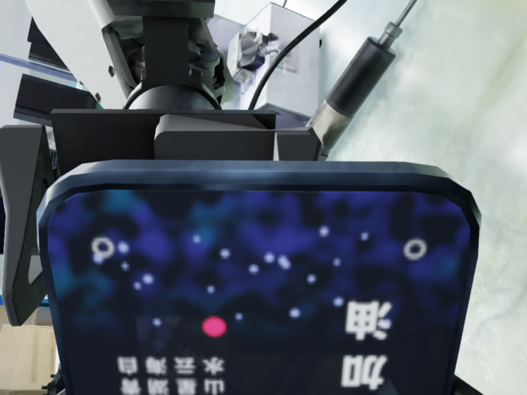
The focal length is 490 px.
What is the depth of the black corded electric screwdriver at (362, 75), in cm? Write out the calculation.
Actual span ≈ 3.2 cm
Edge pixels: (347, 65), (376, 85)
Span in the image = √((376 - 347)² + (85 - 65)²) = 35 px
Distance = focal length × actual span / span in the image = 490 × 3.2 / 35 = 44.8 cm
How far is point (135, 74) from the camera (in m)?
0.317
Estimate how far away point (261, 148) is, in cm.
21.8
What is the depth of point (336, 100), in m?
0.463
